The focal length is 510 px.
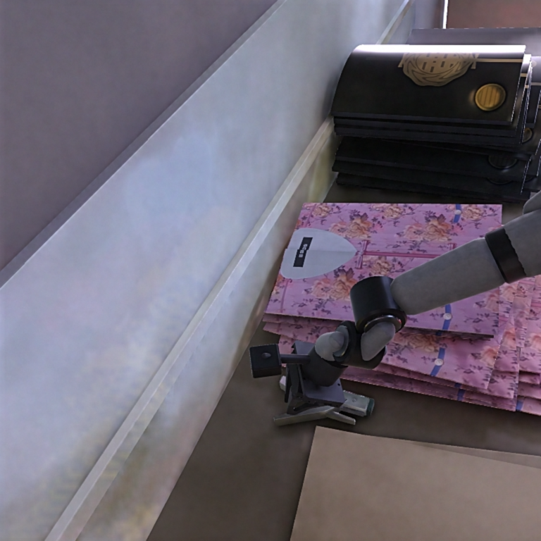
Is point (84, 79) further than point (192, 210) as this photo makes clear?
No

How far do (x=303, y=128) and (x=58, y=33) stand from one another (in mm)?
622

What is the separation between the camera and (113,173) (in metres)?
0.543

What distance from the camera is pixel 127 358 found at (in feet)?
2.030

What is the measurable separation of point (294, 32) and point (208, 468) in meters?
0.756

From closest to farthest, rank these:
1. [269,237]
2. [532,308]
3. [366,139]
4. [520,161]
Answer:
[532,308] < [269,237] < [520,161] < [366,139]

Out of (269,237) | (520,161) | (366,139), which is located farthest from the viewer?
(366,139)

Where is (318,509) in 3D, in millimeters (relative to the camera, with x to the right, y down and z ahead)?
(66, 329, 700)

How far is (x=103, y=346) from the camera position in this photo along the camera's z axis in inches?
22.55

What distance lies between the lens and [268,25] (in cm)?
81.4

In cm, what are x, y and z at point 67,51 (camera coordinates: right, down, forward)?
(-19.3, -20.7, 48.3)

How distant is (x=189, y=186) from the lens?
2.236ft

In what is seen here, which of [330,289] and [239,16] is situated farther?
[330,289]

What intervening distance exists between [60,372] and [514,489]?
0.594 meters

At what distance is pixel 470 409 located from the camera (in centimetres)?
79.1

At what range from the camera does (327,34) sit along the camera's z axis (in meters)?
1.071

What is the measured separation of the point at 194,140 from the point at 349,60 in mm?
669

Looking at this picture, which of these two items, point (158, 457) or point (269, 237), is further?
point (269, 237)

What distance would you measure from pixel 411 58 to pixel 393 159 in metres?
0.225

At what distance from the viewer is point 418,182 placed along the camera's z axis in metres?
1.139

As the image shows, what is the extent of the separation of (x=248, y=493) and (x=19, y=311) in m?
0.457

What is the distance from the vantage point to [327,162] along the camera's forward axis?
121.1cm

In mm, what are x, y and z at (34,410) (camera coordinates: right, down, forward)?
(-229, 136, 495)
